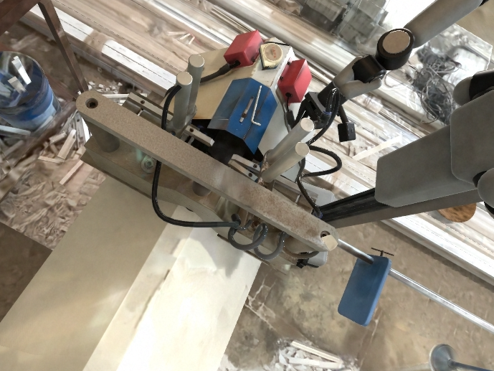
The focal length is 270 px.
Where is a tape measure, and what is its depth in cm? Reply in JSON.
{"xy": [268, 62], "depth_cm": 75.4}
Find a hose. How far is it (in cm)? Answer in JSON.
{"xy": [203, 223], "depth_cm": 41.3}
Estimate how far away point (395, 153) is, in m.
0.87
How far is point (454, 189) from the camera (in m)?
0.70
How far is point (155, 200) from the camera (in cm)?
42.4
